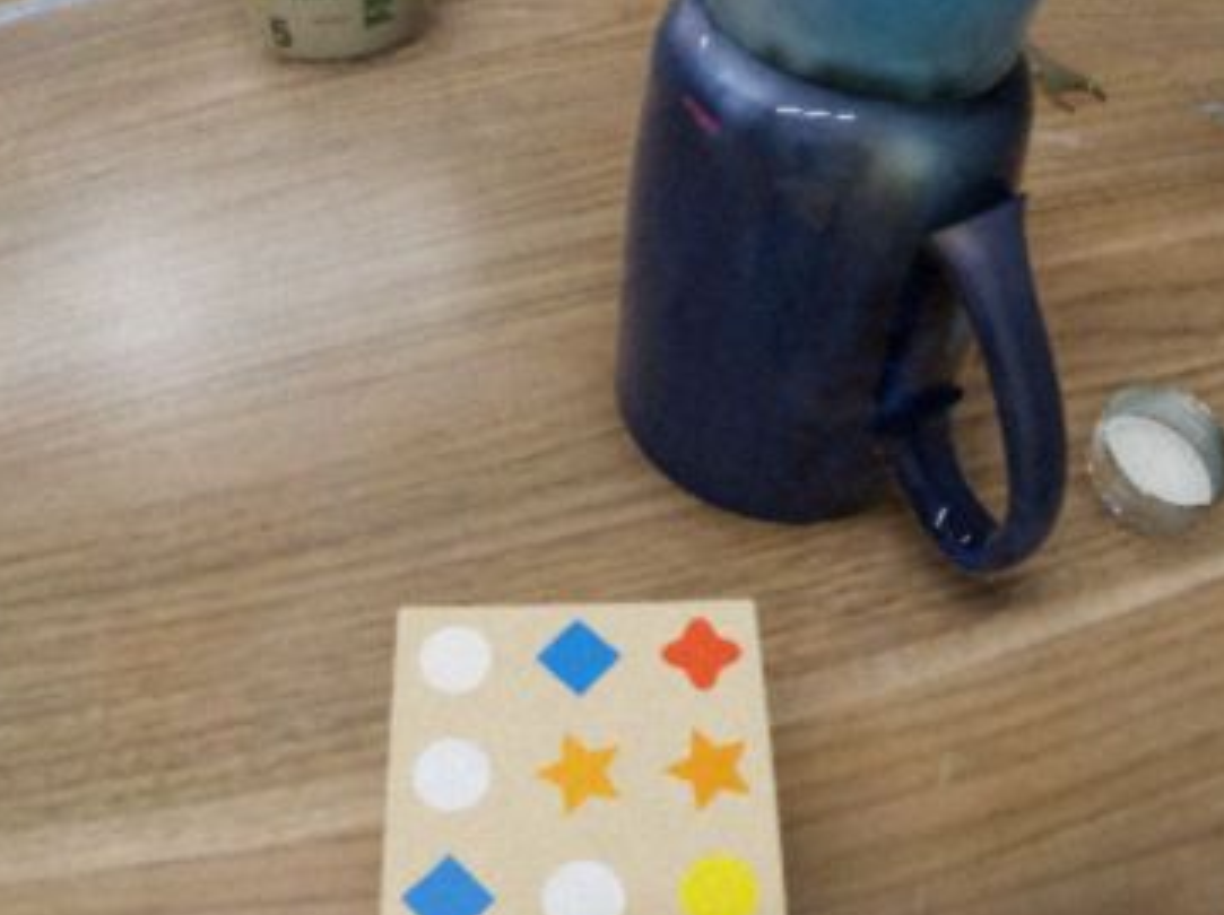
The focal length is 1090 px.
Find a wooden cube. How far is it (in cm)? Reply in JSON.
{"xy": [591, 889], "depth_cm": 14.1}
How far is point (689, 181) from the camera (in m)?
0.187
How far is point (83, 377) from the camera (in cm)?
27.9
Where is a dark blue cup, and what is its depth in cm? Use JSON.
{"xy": [737, 238], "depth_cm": 18.6}
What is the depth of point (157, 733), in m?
0.218
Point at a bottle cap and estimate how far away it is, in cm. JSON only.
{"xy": [1174, 435], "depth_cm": 24.7}
